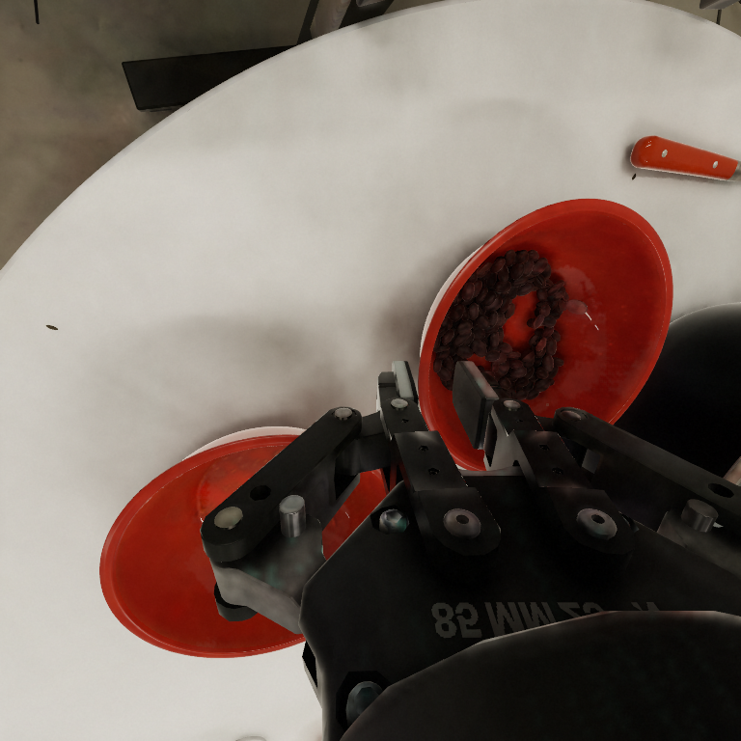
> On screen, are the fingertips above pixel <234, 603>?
Yes.
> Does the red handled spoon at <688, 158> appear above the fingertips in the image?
Yes.
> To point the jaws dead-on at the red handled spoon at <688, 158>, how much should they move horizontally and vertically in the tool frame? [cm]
right by 17.2, up by 9.5
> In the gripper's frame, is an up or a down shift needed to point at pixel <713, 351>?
down
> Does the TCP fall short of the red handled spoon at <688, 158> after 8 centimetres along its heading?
Yes.
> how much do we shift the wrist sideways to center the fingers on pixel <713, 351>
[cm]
right by 20.5
